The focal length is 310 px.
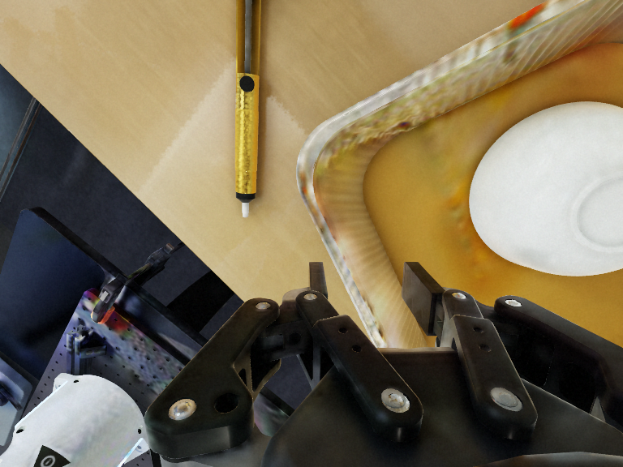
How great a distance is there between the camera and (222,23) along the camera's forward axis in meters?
0.255

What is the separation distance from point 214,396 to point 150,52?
310mm

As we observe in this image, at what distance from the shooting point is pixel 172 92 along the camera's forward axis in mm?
283

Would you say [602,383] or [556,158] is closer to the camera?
[602,383]

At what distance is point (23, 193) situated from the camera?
4.629 ft

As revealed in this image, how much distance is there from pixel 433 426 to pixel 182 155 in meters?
0.302

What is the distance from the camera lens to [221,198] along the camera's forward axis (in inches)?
11.99

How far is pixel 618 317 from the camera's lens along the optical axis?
0.828 ft

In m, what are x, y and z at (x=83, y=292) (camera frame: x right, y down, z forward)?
(-0.361, 0.093, 0.486)

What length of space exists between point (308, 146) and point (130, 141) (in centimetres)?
20.8

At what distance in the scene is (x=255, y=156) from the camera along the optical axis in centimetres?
27.1

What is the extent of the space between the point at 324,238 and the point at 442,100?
12.6 centimetres

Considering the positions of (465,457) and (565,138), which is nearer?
(465,457)

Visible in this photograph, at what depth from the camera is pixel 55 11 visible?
0.931 feet

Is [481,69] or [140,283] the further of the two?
[140,283]

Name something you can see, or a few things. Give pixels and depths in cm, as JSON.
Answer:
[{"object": "yellow cylinder", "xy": [247, 14], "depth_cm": 23.8}]

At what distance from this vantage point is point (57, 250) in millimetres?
469

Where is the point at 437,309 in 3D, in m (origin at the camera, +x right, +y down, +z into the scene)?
(0.054, 0.032, 0.131)
